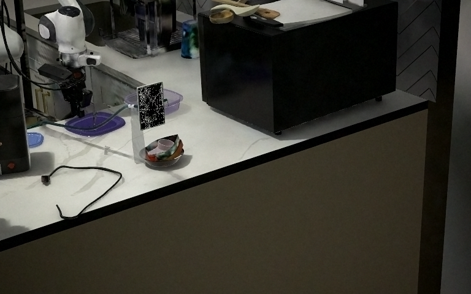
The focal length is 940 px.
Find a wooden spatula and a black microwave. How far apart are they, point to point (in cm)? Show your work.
Wooden spatula: at (271, 16), depth ~ 281.7 cm
Black microwave: at (279, 76), depth ~ 277.4 cm
Offset in the image plane ~ 18.7 cm
Depth offset = 281.7 - 277.4 = 4.3 cm
Total distance = sqrt(offset in the image plane**2 + depth offset**2) = sqrt(18.7**2 + 4.3**2) = 19.2 cm
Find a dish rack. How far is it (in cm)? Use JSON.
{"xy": [124, 43], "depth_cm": 378.4}
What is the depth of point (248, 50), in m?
2.814
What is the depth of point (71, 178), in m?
2.632
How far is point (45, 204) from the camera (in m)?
2.487
